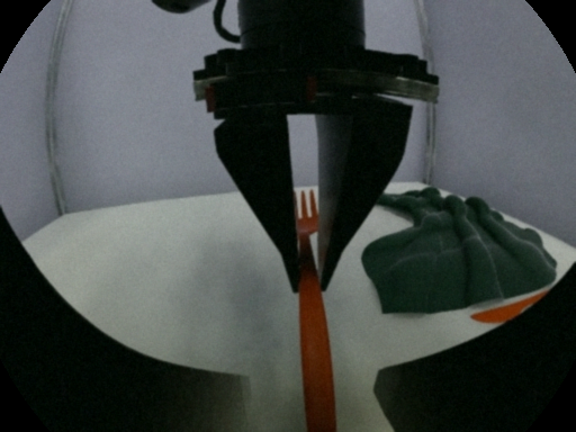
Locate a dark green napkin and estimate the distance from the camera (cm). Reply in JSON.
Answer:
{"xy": [435, 252], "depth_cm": 20.8}

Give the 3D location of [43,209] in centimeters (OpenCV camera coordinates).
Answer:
(-66.3, -1.7, 33.3)

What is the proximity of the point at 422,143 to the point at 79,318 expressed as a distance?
844mm

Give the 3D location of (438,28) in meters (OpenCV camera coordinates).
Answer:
(0.533, -0.665, 0.450)

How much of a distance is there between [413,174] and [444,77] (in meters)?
0.383

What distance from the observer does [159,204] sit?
1.465 ft

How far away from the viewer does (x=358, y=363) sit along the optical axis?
10.8cm

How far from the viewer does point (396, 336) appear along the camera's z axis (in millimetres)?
124

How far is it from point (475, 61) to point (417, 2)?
336 millimetres

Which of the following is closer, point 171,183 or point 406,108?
point 406,108

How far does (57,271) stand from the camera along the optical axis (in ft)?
0.560

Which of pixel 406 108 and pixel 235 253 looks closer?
pixel 406 108

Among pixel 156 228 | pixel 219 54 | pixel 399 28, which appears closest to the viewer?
pixel 219 54

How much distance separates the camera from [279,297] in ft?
0.567

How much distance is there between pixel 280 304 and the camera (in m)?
0.165

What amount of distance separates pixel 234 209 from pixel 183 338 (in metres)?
0.284

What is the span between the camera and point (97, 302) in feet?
0.467

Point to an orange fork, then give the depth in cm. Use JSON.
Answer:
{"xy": [324, 415], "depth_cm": 4.9}

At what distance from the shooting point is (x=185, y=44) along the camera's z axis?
39.3cm
